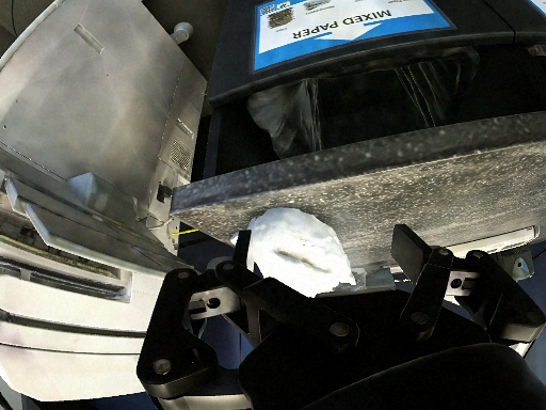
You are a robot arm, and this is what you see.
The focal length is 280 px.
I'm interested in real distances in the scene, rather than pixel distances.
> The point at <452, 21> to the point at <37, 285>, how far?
Approx. 77.3 centimetres.
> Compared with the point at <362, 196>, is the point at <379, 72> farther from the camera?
Yes.
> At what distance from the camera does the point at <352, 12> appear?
Approx. 32.7 centimetres.
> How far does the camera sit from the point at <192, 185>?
Approx. 29.2 centimetres.
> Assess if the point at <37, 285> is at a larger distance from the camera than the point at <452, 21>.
Yes.
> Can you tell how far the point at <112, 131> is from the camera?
Approx. 58.2 centimetres.
